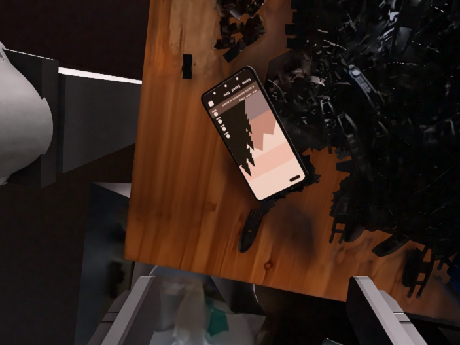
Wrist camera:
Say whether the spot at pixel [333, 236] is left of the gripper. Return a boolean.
false

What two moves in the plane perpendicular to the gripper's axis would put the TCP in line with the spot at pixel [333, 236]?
right by 13.0 centimetres and down by 12.2 centimetres

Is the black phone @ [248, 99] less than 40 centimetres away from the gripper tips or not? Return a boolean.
true

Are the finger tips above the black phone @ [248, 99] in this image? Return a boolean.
false

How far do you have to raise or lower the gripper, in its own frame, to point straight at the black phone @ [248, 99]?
up by 7.6 centimetres

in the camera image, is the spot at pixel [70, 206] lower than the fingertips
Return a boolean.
false

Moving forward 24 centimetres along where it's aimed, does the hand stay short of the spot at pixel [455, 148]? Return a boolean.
false

